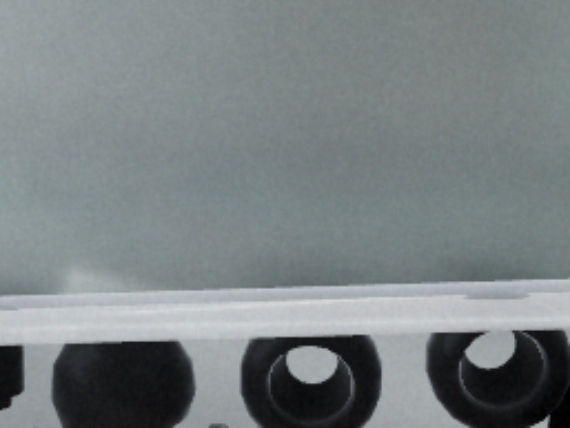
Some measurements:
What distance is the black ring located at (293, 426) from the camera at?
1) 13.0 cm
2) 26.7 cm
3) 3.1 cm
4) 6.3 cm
1)
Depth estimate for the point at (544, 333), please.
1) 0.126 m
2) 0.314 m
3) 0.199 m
1)
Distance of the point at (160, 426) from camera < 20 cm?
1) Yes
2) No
1)
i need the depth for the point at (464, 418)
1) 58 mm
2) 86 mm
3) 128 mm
3)
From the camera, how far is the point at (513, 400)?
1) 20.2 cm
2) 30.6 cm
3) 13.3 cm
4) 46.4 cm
3)
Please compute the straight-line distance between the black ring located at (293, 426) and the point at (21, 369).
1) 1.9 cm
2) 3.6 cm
2)
